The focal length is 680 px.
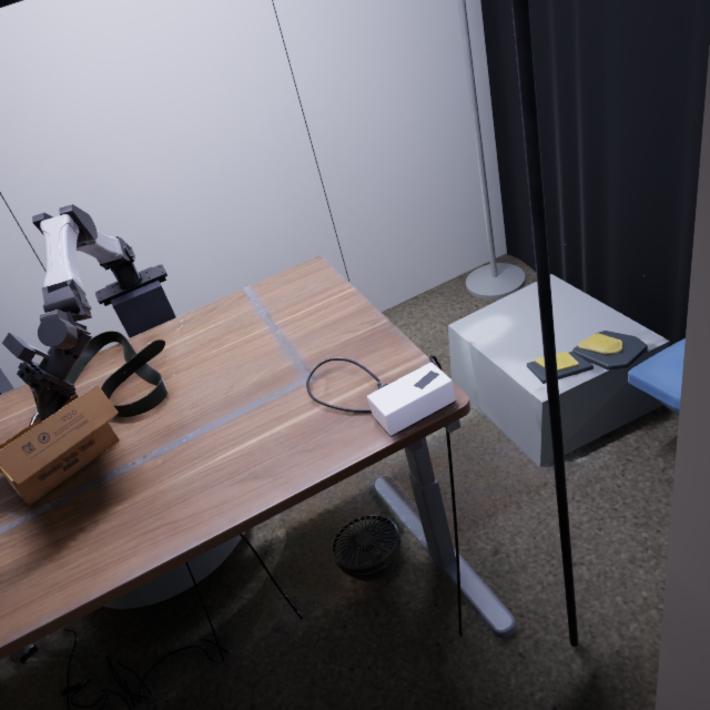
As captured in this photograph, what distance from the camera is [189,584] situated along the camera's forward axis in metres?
2.028

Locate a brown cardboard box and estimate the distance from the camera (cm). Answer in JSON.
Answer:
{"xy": [47, 447], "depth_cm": 114.8}

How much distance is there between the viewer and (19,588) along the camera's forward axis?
1.129 meters

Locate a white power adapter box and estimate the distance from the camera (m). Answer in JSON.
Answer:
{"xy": [403, 409], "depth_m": 1.189}

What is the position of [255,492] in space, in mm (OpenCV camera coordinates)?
(-172, 237, 1179)

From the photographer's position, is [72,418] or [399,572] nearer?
[72,418]

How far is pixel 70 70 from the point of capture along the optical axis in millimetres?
2105

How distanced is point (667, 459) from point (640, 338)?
380mm

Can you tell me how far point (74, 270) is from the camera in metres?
1.433

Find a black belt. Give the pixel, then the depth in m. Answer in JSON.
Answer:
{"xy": [139, 359], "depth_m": 1.540}

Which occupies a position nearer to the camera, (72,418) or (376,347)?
(72,418)

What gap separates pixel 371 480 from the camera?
7.518 ft

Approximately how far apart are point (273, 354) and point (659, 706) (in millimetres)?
1172

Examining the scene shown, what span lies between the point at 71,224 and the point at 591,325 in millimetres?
1602

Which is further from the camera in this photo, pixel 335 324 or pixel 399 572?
pixel 399 572

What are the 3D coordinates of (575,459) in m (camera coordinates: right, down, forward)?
(0.699, 0.333, 2.166)

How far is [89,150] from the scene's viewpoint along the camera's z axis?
7.334ft

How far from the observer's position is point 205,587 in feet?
6.901

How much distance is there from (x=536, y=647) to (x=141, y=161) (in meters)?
1.927

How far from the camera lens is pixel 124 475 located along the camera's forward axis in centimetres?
129.0
